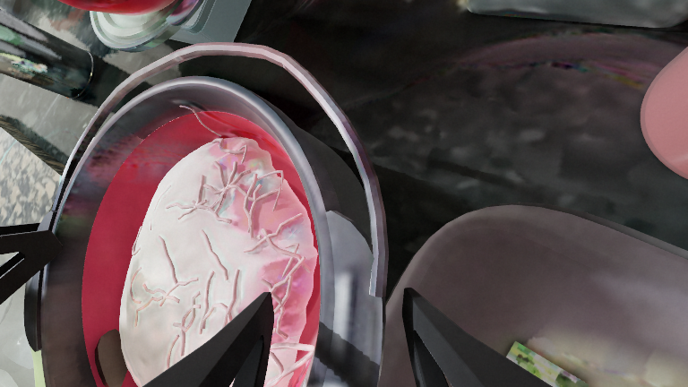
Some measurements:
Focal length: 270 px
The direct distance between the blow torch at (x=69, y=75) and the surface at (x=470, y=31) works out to 19.0 inches.
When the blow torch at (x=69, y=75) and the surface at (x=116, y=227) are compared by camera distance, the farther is the blow torch at (x=69, y=75).
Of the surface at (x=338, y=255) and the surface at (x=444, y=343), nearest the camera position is the surface at (x=444, y=343).
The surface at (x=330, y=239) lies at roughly 3.9 inches from the camera.
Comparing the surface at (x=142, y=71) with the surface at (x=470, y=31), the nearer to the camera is the surface at (x=142, y=71).
